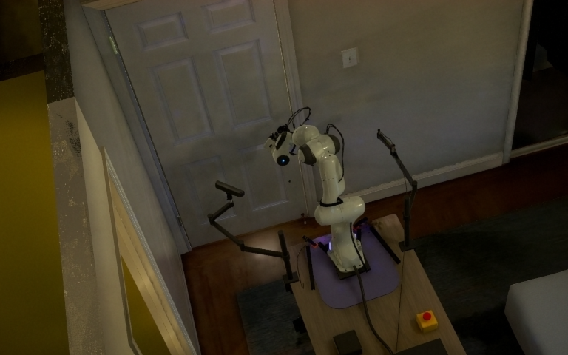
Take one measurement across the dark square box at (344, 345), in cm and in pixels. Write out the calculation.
Real span: about 11.7 cm
Edge pixels: (336, 348), (359, 340)
Apparent span = sqrt((359 - 336)^2 + (348 - 340)^2) = 24 px
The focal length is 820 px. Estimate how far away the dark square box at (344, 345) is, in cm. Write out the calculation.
Depth = focal length * real span / apparent span = 820 * 11.7 / 24 = 399.8 cm
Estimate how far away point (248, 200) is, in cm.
520.3
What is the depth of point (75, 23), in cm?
347.8
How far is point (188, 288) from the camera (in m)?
5.254
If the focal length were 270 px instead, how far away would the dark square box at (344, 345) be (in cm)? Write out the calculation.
Depth = focal length * real span / apparent span = 270 * 11.7 / 24 = 131.6 cm
